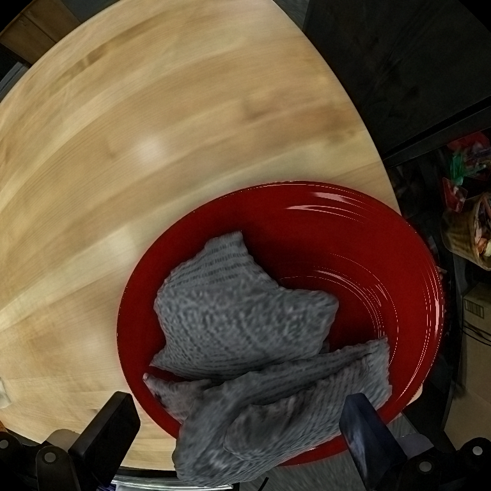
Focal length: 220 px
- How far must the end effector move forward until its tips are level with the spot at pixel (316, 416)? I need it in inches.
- about 0.5 in
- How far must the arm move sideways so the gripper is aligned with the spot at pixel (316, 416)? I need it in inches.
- 1.7 in to the right
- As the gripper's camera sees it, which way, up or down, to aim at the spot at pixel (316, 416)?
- down
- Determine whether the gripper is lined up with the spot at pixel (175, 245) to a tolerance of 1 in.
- nope
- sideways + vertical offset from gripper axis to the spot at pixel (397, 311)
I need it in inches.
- 4.7 in to the right; 0.5 in up
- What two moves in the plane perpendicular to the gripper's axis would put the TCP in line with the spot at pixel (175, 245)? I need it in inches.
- 1.5 in to the left; 2.6 in up
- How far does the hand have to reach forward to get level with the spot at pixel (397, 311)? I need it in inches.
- about 2.4 in
